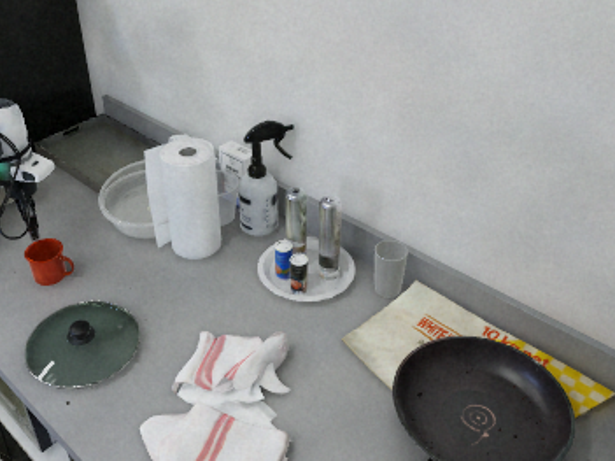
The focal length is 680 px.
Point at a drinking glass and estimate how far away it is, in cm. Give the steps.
Position in the image: (389, 249)
Edges: (391, 240), (391, 297)
Size in pixels = 297 − 240 = 57 px
True size ≈ 13.0 cm
Distance = focal length × true size ÷ size in pixels = 680 × 13.0 ÷ 57 = 155.1 cm
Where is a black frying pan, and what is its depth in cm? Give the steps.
Position in the image: (470, 411)
Edges: (392, 398), (569, 398)
Size in pixels = 569 − 392 = 177 px
True size ≈ 31.4 cm
Distance = focal length × true size ÷ size in pixels = 680 × 31.4 ÷ 177 = 120.6 cm
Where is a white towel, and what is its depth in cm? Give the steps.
Position in the image: (216, 365)
Edges: (194, 353), (281, 383)
Size in pixels = √((281 − 194)² + (383 − 353)²) = 92 px
True size ≈ 18.9 cm
Distance = focal length × true size ÷ size in pixels = 680 × 18.9 ÷ 92 = 139.7 cm
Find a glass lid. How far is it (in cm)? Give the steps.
Position in the image: (91, 339)
Edges: (24, 345), (138, 345)
Size in pixels = 138 − 24 = 114 px
True size ≈ 24.7 cm
Distance = focal length × true size ÷ size in pixels = 680 × 24.7 ÷ 114 = 147.3 cm
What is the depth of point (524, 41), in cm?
114.2
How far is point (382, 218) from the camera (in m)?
1.569
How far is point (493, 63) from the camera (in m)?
1.202
